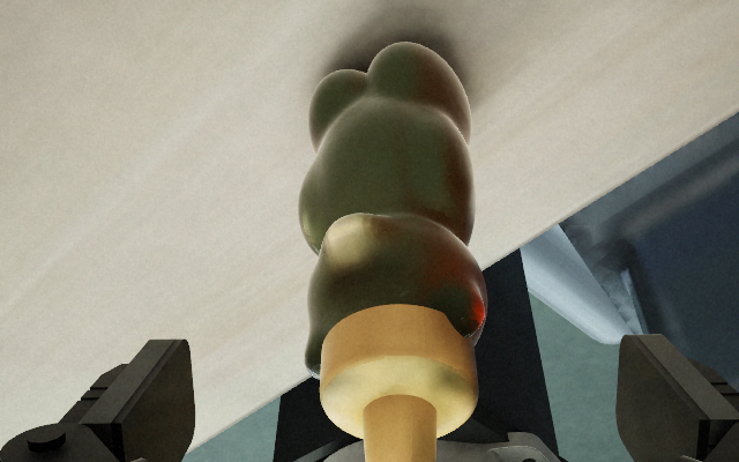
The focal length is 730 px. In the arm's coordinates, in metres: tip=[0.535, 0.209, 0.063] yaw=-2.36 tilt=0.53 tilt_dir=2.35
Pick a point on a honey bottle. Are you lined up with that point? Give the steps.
Honey bottle: at (358, 195)
Spot straight below the gripper: (395, 22)
Offset right in the picture ≈ -0.013 m
Offset up in the picture ≈ -0.014 m
Picture right, in the arm's axes = (cos(yaw), sin(yaw)) = (cos(-2.36), sin(-2.36)) = (-0.710, -0.704)
Picture up, in the arm's axes = (-sin(yaw), cos(yaw)) = (0.704, -0.710)
Move = offset right · picture right + offset up · picture up = -0.013 · (-0.710, -0.704) + (-0.014) · (0.704, -0.710) = (-0.001, 0.019) m
Target = tip + move = (0.535, 0.209) + (-0.001, 0.019) = (0.534, 0.228) m
Distance to move = √((-0.001)² + 0.019²) = 0.019 m
Lined up (within 0.02 m)? 0.019 < 0.02, so yes
